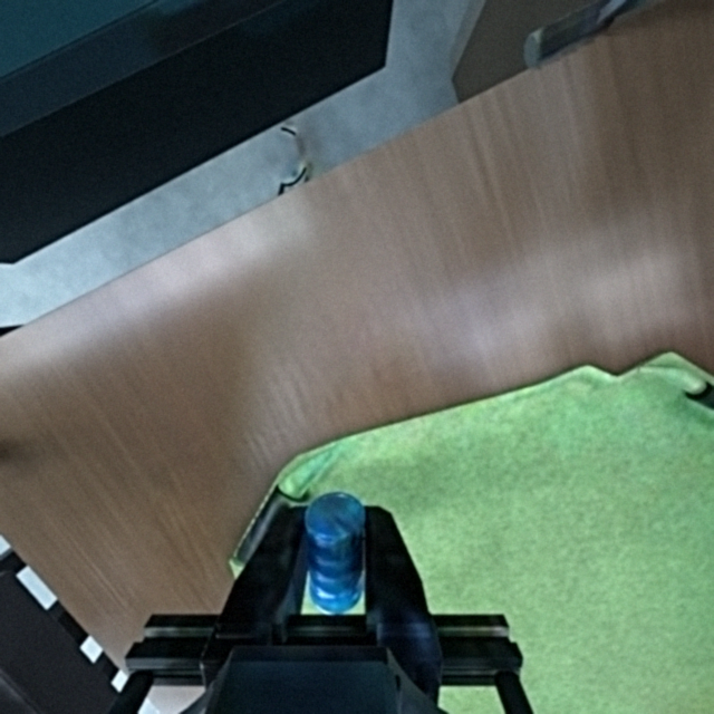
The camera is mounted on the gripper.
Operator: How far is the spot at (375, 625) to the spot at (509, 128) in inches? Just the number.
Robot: 6.9
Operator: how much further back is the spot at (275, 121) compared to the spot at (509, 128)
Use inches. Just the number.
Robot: 7.1
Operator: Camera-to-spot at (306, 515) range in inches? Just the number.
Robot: 4.1
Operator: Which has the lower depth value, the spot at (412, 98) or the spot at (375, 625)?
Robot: spot at (375, 625)
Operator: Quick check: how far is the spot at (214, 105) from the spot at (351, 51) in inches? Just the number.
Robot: 5.1
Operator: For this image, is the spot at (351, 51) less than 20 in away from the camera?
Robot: Yes
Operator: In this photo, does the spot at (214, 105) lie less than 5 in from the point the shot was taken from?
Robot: No
